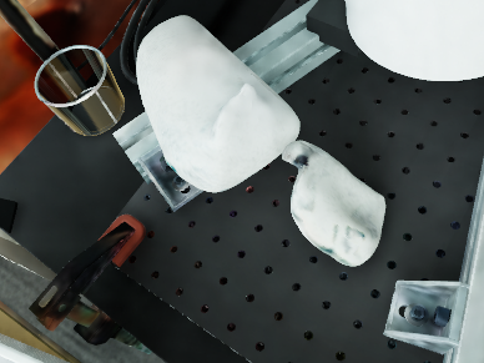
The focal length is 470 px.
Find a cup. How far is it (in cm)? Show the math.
Location: (70, 90)
Edges: (51, 56), (117, 122)
Size in the image = √((117 − 51)² + (122 − 56)²) = 93 px
Real size ≈ 8.6 cm
Depth = focal length × real size / size in the image = 470 × 8.6 / 93 = 43.5 cm
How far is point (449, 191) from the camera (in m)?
0.36
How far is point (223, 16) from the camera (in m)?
0.51
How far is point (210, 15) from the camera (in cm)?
49.5
